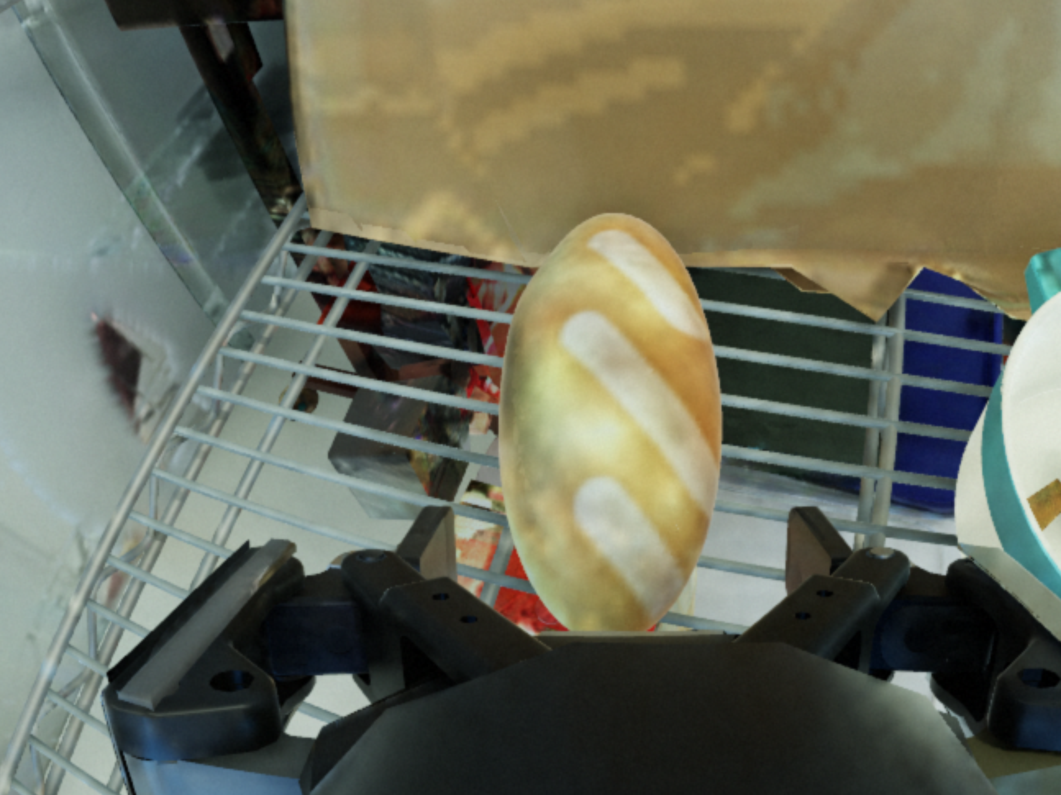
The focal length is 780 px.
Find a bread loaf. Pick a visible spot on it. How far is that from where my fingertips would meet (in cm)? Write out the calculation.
Where the fingertips would meet: at (621, 535), depth ≈ 19.0 cm
Bread loaf: at (597, 456), depth ≈ 18.9 cm
Forward = object depth - fingertip depth = 18.9 - 19.0 = -0.1 cm
Right of the fingertips ≈ -0.6 cm
Down from the fingertips ≈ -2.0 cm
Distance = √(forward² + right² + down²) = √((-0.1)² + (-0.6)² + (-2.0)²) = 2.1 cm
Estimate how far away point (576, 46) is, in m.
0.271
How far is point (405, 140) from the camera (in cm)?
30.3
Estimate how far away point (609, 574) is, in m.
0.180
